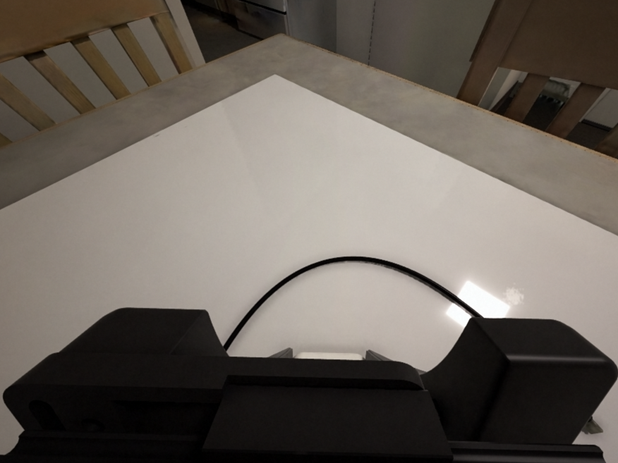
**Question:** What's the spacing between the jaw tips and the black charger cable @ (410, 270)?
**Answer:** approx 89 millimeters

